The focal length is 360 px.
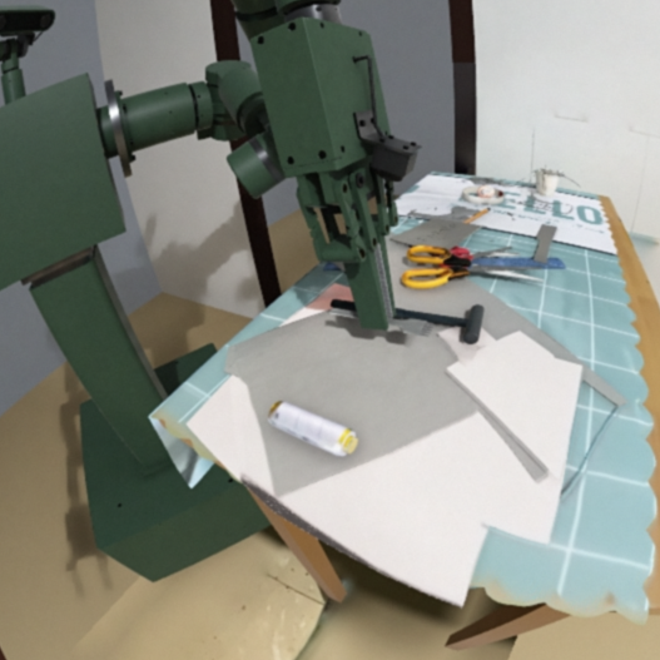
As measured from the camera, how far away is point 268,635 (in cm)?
71.3

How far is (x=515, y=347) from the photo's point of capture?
304 millimetres

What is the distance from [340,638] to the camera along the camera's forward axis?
2.284ft

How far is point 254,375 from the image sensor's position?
325 millimetres

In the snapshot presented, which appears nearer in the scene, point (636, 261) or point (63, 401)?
point (636, 261)

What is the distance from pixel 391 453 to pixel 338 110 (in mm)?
225

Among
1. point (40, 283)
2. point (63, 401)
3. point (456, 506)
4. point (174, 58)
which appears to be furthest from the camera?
point (63, 401)

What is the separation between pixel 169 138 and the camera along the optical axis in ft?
1.835

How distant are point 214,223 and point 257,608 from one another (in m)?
1.545

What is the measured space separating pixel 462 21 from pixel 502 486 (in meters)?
1.057

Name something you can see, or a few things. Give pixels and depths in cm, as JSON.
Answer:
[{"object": "white paper sheet", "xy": [516, 371], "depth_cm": 28.1}, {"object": "small black hammer", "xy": [471, 322], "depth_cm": 32.0}, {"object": "large white paper", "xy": [435, 559], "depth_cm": 17.7}, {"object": "white thread spool", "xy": [312, 428], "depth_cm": 24.7}, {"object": "orange-handled scissors", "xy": [450, 274], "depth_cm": 39.7}]

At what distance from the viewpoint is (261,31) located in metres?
0.229

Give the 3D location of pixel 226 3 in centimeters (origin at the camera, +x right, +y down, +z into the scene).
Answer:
(-41.7, -118.9, 91.7)

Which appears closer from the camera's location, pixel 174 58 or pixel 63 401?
pixel 174 58

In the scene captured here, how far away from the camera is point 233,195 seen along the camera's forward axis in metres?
1.454

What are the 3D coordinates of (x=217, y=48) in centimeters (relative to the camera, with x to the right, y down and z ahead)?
(-45.3, -105.3, 104.1)

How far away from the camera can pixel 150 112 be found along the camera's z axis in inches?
19.44

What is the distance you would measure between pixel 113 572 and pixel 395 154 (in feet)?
4.347
